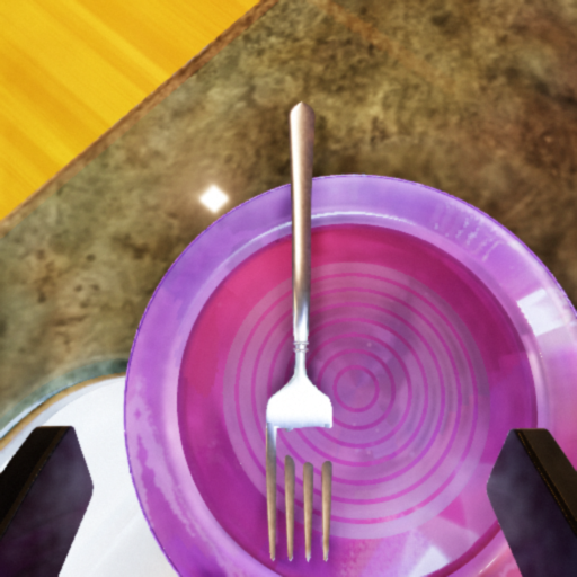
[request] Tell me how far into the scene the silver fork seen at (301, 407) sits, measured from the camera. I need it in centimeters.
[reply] I'd estimate 17.1 centimeters.
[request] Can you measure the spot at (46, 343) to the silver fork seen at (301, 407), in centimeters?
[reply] ~12.0 centimeters
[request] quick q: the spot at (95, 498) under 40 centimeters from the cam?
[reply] Yes
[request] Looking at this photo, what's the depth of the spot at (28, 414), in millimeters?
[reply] The depth is 180 millimeters.
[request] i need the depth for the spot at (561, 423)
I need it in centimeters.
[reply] It's about 16.6 centimeters away.
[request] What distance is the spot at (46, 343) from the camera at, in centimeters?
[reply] Looks like 18.7 centimeters.
